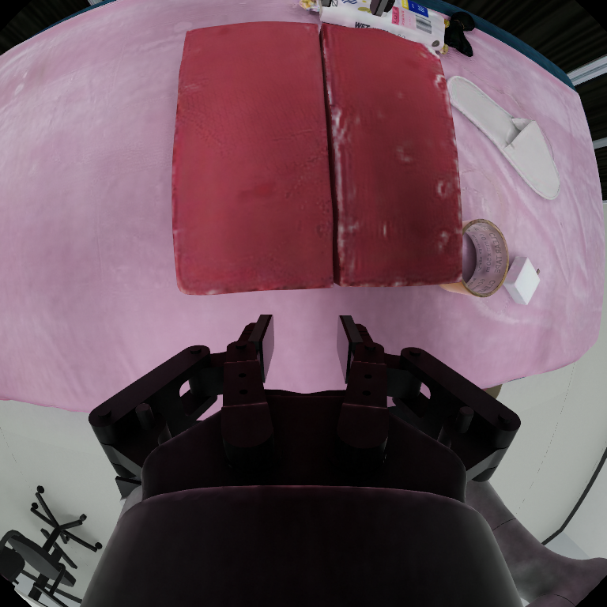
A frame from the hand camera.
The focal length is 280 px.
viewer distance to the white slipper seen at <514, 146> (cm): 29
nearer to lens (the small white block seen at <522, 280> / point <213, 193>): point <213, 193>
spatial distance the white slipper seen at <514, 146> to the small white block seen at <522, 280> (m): 0.21
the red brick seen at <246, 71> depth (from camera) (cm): 16
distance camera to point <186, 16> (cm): 23
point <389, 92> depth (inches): 7
